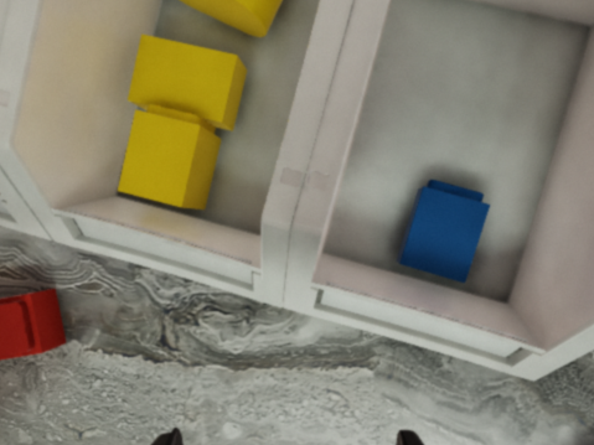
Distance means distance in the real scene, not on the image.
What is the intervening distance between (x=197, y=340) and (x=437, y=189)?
150 millimetres

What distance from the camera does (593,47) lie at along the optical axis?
0.652 ft

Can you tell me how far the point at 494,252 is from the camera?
21.0 cm

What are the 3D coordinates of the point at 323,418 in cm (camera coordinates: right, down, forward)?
(1.4, 10.7, 22.5)

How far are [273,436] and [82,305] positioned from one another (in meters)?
0.131

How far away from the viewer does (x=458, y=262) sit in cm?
19.7

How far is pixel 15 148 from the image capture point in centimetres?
16.3

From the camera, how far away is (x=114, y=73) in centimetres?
21.1

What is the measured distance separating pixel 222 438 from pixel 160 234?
0.125m

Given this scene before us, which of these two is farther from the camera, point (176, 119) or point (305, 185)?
point (176, 119)

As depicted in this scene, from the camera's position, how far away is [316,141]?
144 millimetres

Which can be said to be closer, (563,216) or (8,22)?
(8,22)

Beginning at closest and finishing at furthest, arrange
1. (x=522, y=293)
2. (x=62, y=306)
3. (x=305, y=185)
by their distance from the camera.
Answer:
(x=305, y=185)
(x=522, y=293)
(x=62, y=306)

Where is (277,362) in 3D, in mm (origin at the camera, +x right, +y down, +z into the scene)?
(-11, 77, 228)

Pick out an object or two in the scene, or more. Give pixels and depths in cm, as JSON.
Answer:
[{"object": "blue toy brick", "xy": [444, 210], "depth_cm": 19.8}, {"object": "red toy brick", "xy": [34, 322], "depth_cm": 22.4}, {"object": "yellow toy brick", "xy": [185, 66], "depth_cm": 20.6}]

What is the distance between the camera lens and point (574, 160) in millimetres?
185

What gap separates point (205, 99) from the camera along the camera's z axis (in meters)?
0.205

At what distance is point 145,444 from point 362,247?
167 millimetres
